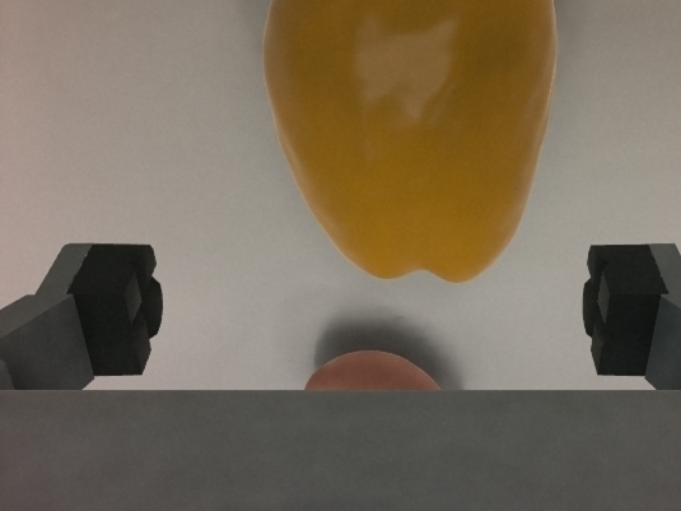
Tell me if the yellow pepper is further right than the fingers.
Yes.

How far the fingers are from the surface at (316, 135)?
About 0.054m.

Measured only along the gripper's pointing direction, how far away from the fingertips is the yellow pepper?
About 0.047m.

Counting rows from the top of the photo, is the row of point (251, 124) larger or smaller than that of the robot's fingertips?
Smaller.

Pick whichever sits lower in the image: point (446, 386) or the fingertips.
Point (446, 386).

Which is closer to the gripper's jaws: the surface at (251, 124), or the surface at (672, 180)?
The surface at (251, 124).

